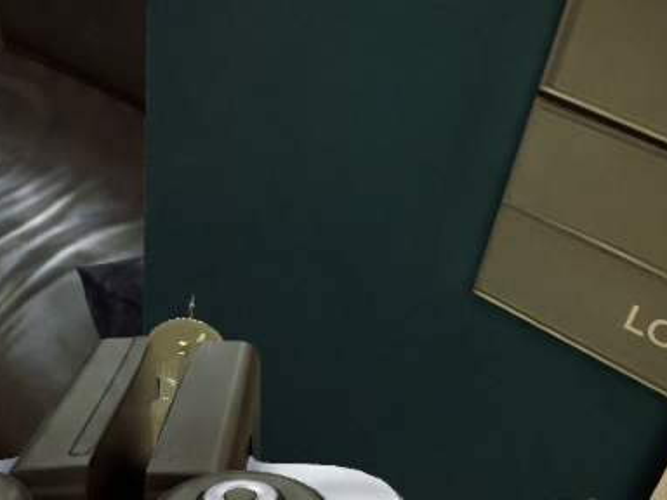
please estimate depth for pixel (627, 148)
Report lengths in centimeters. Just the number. 25.8
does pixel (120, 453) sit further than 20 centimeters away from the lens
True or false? False
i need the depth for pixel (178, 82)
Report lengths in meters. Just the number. 0.363
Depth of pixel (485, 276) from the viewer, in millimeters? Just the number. 309
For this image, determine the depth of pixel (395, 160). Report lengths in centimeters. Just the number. 32.4
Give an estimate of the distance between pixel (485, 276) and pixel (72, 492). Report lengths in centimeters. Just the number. 25.4
